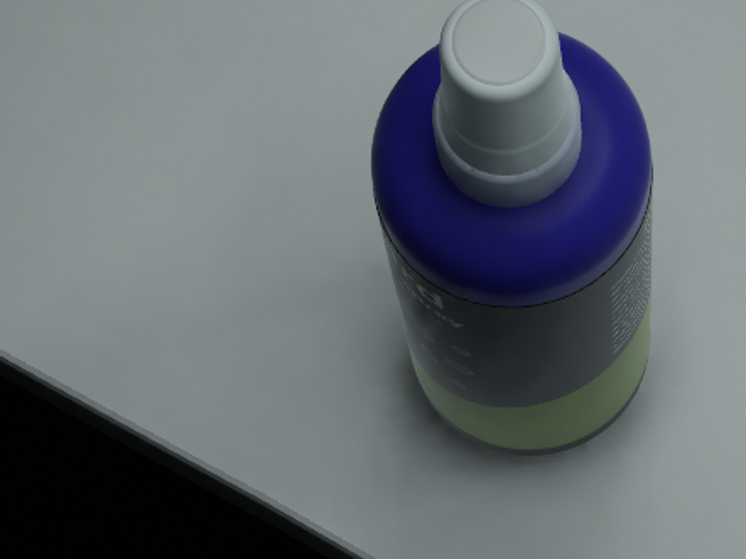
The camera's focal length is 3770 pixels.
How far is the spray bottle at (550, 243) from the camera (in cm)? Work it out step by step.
True span ≈ 4.7 cm
Edges: (388, 259), (651, 234)
Span in the image = sqrt((651 - 388)^2 + (259 - 234)^2) = 264 px
Depth = focal length * true span / span in the image = 3770 * 4.7 / 264 = 67.1 cm
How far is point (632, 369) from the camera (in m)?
0.750
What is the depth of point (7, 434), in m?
1.515
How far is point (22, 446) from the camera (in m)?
1.513
